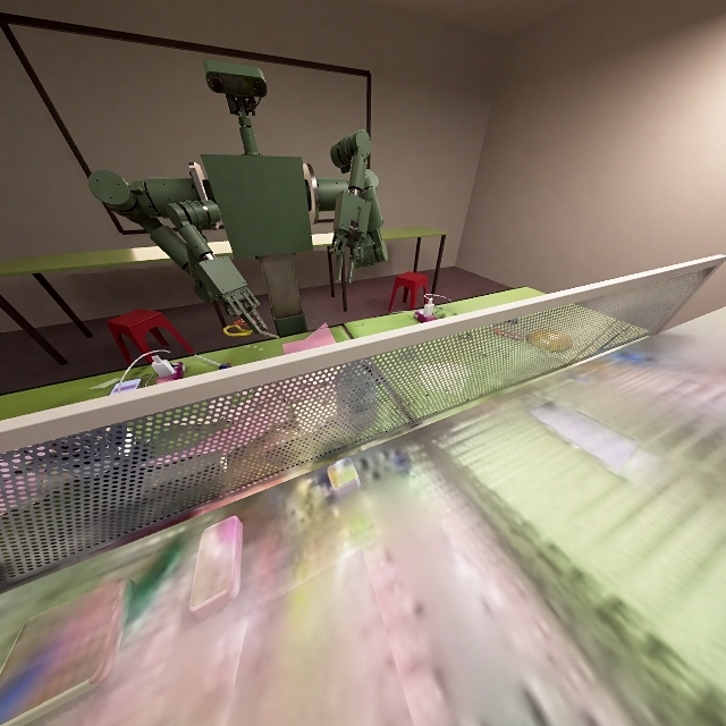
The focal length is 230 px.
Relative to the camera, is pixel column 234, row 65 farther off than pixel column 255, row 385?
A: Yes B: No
A: Yes
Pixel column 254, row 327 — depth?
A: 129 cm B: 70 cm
B: 70 cm
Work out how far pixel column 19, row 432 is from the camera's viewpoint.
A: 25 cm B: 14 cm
A: 25 cm
